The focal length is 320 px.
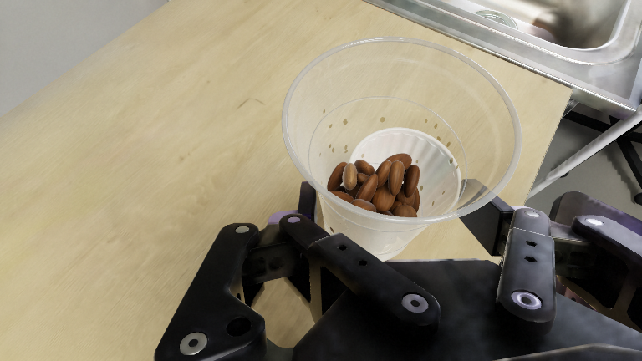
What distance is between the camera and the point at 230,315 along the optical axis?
0.076m

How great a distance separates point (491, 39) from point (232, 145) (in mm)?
458

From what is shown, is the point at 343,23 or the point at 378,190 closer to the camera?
the point at 378,190

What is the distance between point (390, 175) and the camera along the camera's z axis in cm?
19.0

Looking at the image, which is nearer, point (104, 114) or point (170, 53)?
point (104, 114)

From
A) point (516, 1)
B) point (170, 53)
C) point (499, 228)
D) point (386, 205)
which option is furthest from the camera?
point (516, 1)

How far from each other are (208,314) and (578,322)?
3.45 inches

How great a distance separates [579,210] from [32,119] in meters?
0.880

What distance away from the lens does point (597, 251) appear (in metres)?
0.111

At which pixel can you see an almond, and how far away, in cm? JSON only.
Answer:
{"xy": [385, 190], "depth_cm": 19.7}

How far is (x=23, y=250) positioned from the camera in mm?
358

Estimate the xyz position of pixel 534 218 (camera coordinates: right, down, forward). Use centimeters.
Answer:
(7.7, 1.4, 11.5)

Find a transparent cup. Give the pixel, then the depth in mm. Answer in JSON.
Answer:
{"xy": [440, 124], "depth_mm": 176}

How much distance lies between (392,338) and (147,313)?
339 millimetres

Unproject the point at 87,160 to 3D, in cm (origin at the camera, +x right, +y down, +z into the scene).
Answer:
(-30.4, -2.7, 41.3)

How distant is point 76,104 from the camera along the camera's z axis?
45.6 centimetres

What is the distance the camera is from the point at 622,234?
105 millimetres

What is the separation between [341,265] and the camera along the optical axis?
87 mm

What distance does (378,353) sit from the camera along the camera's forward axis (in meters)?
0.068
